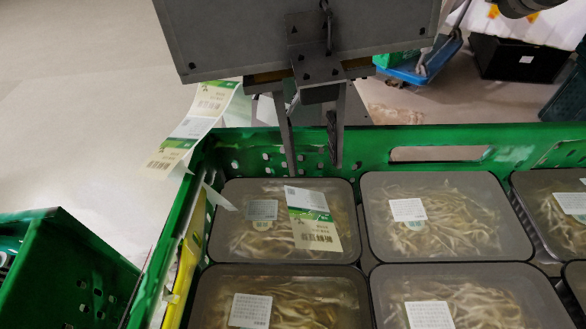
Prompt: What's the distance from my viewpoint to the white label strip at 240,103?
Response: Roughly 37.5 centimetres

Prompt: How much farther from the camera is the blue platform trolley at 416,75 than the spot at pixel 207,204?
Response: Roughly 120.6 centimetres

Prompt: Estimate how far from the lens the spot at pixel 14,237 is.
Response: Roughly 30.9 centimetres

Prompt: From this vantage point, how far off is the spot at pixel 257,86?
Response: Roughly 18.3 centimetres

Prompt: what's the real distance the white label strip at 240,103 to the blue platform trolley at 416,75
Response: Roughly 147.6 centimetres

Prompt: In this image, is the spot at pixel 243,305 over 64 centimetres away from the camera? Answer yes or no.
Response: No

